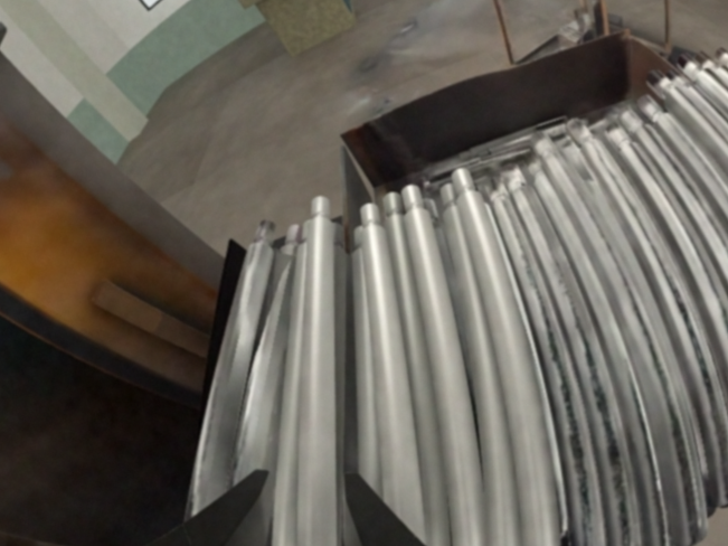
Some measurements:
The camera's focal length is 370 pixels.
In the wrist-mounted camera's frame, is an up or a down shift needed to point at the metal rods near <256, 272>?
Up.
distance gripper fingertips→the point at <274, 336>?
2.9 inches.
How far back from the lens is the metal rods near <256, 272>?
6.5 inches.
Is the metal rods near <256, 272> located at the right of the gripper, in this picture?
No.
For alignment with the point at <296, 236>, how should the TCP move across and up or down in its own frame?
Left: 0.5 inches; up: 2.7 inches.
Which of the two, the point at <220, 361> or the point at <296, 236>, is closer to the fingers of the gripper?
The point at <220, 361>.
